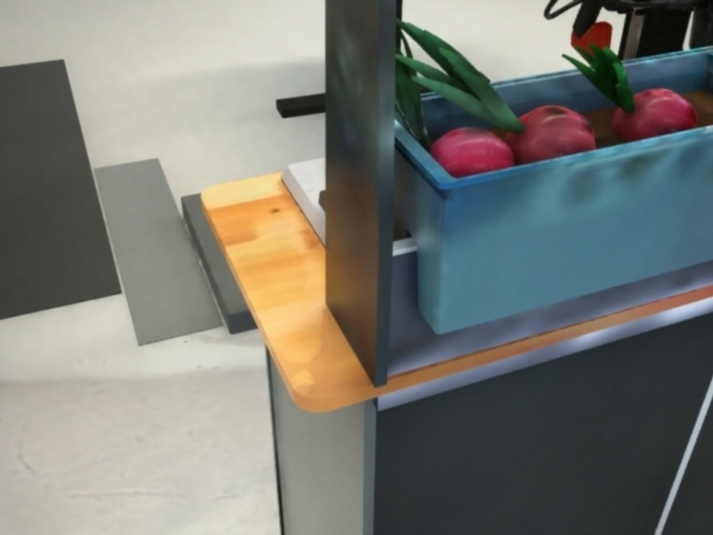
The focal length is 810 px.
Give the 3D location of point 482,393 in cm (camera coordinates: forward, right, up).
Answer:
(59.7, 9.4, -9.4)

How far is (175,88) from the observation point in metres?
2.28

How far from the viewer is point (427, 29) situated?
267.2 centimetres

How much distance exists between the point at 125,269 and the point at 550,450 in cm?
110.7

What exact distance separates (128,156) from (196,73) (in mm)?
505

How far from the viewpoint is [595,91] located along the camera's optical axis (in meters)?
0.52

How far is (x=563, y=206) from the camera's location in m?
0.45

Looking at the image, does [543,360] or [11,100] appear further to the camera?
[11,100]

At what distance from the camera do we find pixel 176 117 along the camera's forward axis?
6.995ft

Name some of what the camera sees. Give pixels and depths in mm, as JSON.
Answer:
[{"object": "toy radish", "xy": [663, 120], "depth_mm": 480}, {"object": "red radish", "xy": [468, 92], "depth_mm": 459}]

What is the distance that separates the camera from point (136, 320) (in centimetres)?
146.3

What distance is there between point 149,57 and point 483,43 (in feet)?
3.43

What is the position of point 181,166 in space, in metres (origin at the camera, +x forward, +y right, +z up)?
(1.923, -0.415, 0.239)

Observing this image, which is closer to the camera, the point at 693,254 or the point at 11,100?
the point at 693,254

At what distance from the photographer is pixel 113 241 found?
1663 mm

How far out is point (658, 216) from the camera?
49.3 cm

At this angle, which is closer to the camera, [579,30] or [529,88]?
[529,88]

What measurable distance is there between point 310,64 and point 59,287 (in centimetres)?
117.6
